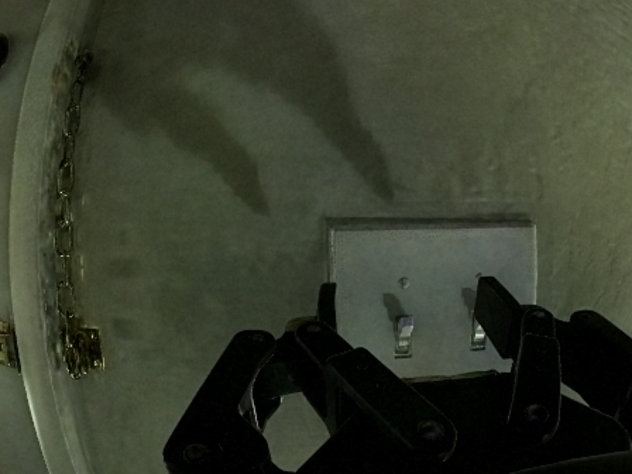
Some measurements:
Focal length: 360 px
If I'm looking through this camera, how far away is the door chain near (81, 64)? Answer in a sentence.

From the viewpoint of this photo, the door chain near (81, 64) is 7.5 in away.

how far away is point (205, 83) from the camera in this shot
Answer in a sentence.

Point (205, 83) has a depth from the camera of 8.0 in.

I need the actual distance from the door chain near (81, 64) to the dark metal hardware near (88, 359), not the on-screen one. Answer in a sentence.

The actual distance between the door chain near (81, 64) and the dark metal hardware near (88, 359) is close to 7.6 in.

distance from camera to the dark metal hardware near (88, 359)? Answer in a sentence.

The dark metal hardware near (88, 359) appears at a camera distance of 7.7 in.

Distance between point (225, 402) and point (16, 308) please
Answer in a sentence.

A string stretched from point (225, 402) to point (16, 308) would measure 8.6 in.

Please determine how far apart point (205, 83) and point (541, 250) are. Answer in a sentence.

The distance of point (205, 83) from point (541, 250) is about 9.1 in.

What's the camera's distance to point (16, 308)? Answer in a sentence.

The distance from the camera to point (16, 308) comes out to 7.6 in.

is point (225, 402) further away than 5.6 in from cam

no

